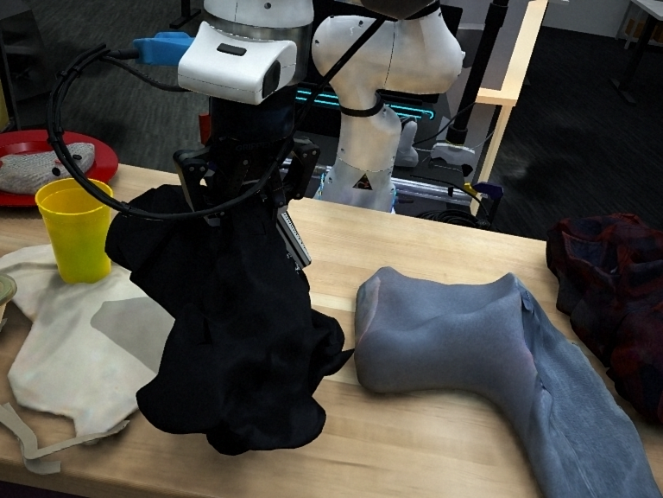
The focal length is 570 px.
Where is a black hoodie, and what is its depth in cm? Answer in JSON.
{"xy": [243, 363], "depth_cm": 49.2}
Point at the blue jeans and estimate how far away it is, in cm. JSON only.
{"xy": [428, 350], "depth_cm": 65.8}
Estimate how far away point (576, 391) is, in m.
0.707
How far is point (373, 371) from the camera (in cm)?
66.0
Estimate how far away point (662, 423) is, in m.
0.662
